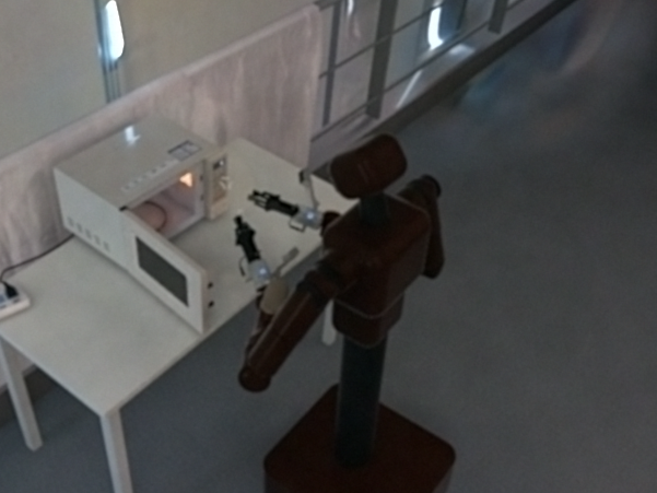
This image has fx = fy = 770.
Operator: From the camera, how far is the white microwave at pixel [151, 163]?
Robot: The white microwave at pixel [151, 163] sits about 2.42m away.
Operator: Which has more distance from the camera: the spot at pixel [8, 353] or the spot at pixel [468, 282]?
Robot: Probably the spot at pixel [468, 282].
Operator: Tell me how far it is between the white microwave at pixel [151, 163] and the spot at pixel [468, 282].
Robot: roughly 1.76m
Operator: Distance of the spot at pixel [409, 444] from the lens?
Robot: Close to 2.60m.
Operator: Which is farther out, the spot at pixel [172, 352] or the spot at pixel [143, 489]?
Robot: The spot at pixel [143, 489], by depth.
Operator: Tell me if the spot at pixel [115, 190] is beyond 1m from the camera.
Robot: yes
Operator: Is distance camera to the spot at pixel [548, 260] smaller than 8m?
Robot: yes
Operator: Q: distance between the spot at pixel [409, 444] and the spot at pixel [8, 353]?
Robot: Approximately 1.34m.
